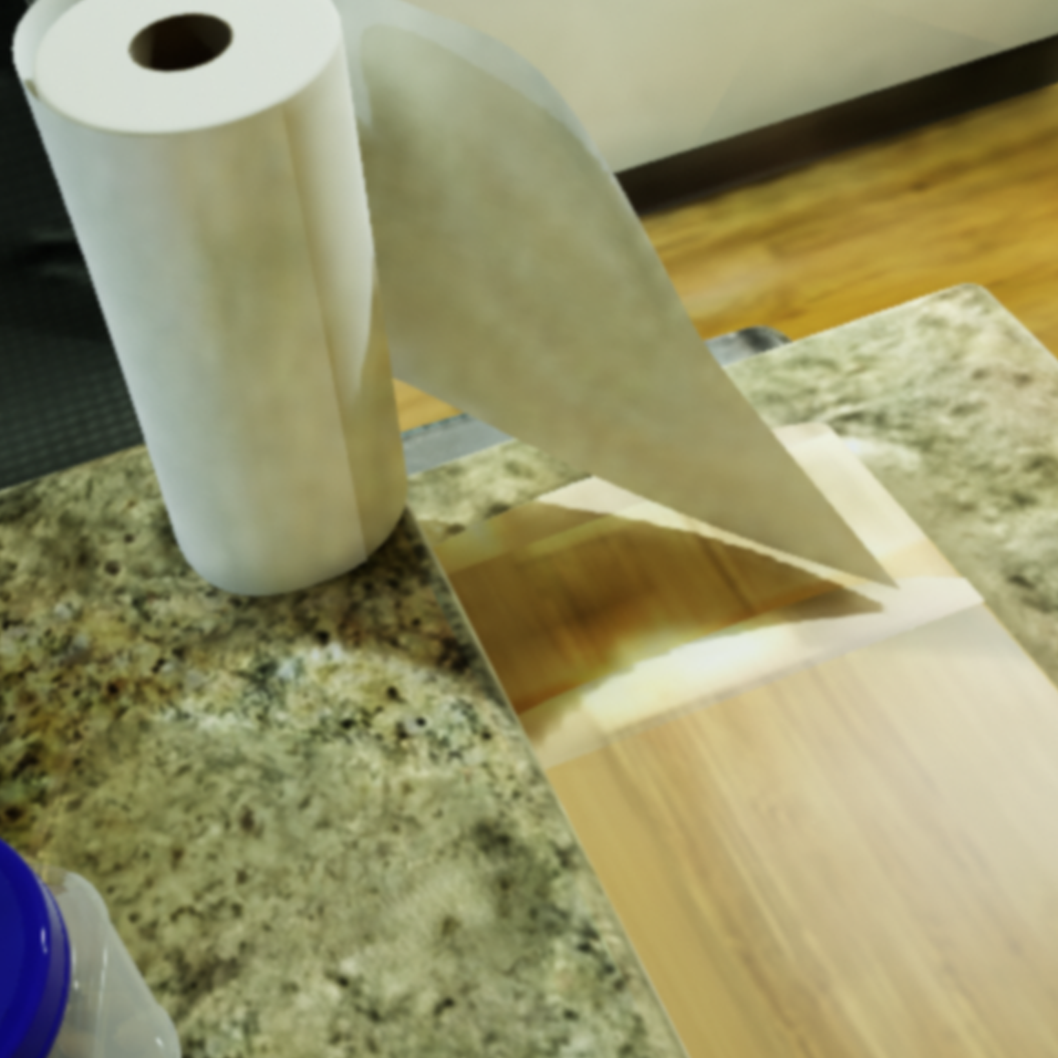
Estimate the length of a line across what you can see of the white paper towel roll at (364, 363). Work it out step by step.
Real size ≈ 26.6 cm
Opposite edges: (164, 502), (621, 188)
Size in the image = √((621 − 164)² + (502 − 188)²) = 554 px
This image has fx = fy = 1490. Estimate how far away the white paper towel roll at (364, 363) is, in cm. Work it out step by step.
Distance from the camera = focal length × real size / size in the image = 1490 × 26.6 / 554 = 71.5 cm
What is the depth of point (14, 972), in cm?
45.9
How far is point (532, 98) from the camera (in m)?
0.660
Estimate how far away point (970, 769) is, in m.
0.765
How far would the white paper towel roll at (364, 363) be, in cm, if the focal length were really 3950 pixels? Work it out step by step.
Distance from the camera = focal length × real size / size in the image = 3950 × 26.6 / 554 = 189.7 cm
